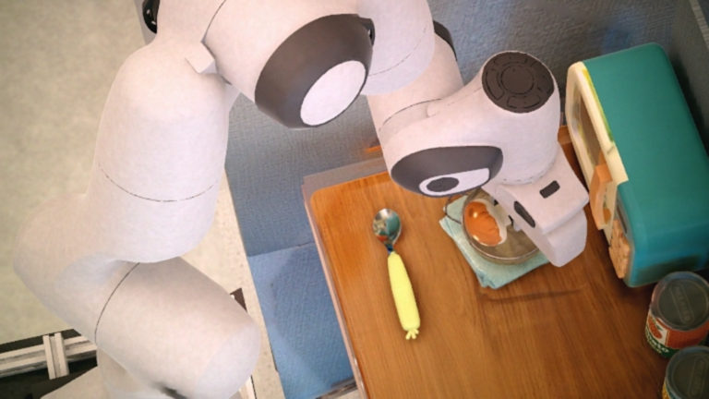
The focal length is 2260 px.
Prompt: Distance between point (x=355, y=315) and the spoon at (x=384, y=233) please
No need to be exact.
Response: 0.1 m

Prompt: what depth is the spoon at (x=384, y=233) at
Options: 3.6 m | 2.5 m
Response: 2.5 m

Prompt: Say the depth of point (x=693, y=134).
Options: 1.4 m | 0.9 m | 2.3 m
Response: 2.3 m

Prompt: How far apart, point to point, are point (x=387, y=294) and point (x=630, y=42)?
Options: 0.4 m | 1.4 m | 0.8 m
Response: 0.4 m

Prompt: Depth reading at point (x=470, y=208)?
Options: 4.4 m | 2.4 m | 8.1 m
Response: 2.4 m

